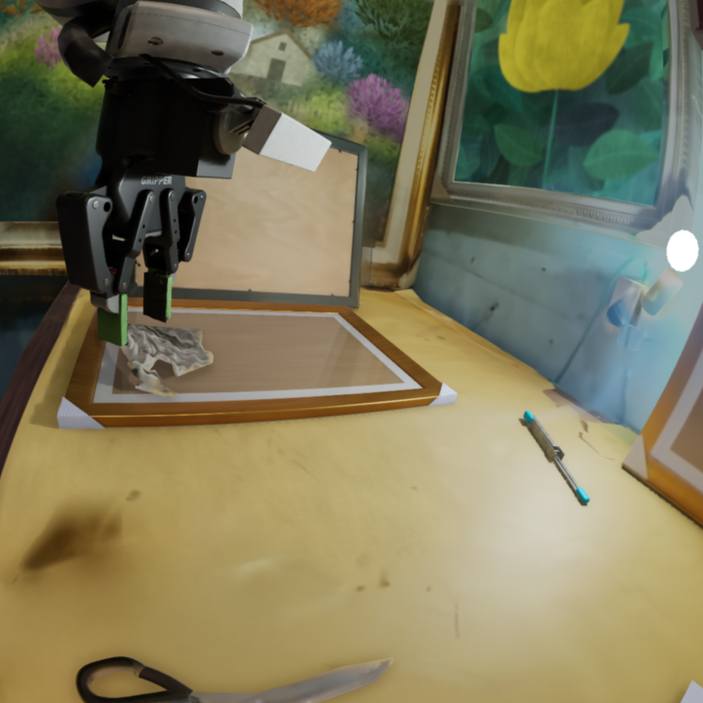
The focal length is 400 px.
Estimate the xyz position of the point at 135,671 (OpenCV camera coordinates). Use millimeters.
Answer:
(-115, 172, 140)

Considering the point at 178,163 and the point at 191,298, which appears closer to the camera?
the point at 178,163

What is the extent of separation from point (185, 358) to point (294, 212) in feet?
1.37

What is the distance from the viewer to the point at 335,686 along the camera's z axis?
6.52 inches

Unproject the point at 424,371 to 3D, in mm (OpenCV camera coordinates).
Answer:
(106, 29, 571)

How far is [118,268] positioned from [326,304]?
23.10 inches

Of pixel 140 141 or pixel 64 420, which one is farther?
pixel 64 420

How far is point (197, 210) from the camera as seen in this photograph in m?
0.28

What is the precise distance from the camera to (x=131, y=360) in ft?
1.28

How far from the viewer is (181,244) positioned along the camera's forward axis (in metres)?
0.30

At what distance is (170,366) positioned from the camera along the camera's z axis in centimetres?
44.7

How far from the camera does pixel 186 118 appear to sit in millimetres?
181

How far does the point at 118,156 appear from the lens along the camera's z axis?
0.18 metres

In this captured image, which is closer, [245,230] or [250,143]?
[250,143]

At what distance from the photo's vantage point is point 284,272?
745 mm

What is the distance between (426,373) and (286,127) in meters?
0.44

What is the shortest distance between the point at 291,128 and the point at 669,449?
53.6 centimetres
